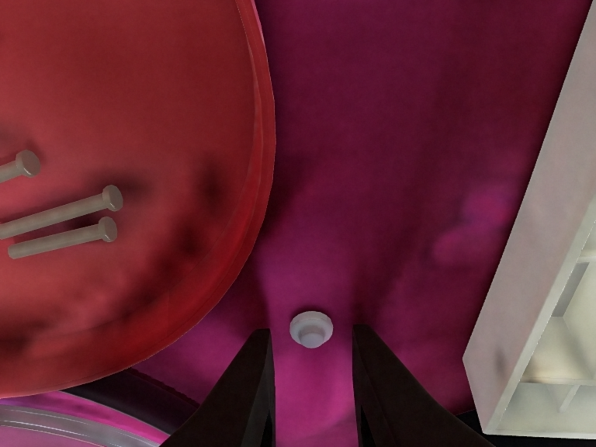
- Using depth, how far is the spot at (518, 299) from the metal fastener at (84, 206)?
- approx. 7 centimeters
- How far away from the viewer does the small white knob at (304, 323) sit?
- approx. 11 centimeters
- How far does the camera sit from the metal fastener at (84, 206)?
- approx. 9 centimeters
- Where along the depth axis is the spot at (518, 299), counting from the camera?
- approx. 10 centimeters
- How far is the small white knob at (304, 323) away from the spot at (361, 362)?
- approx. 2 centimeters
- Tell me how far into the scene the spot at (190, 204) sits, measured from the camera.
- approx. 9 centimeters
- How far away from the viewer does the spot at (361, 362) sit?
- approx. 9 centimeters
